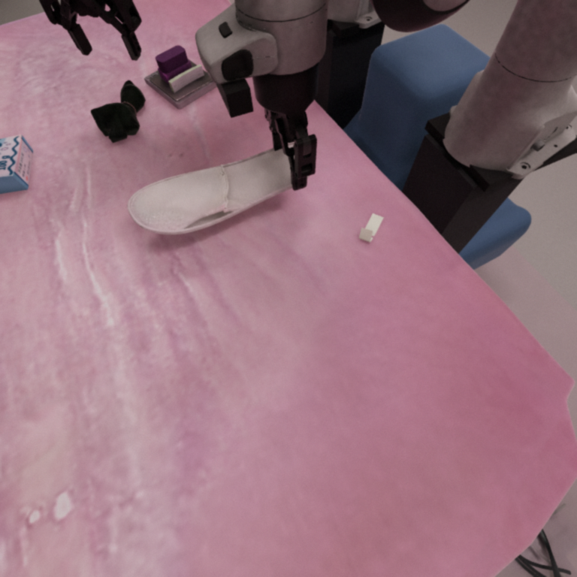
I want to know how far the bent white strip seen at (367,231) is from the camera. Use mm. 485 mm
Give the depth of the black bundled cloth seen at (118,124) relative to the camera. Use mm. 585 mm
Which has the lower depth value, point (515,18) or the kitchen scale seen at (154,80)? Point (515,18)
Answer this for the image: the white slipper seen at (179,203) closer to the camera than the curved light green block seen at (185,78)? Return a boolean. True
Point (562,272) vs point (116,26): how much deeper into the scene is the first (mm)? 775 mm
Is point (64,8) further back in the scene than point (315,85)? Return a boolean. True
What's the z-distance of point (543,60) from the camera (mm)? 394 mm
Quick one: depth of point (321,71) (mm)? 842 mm
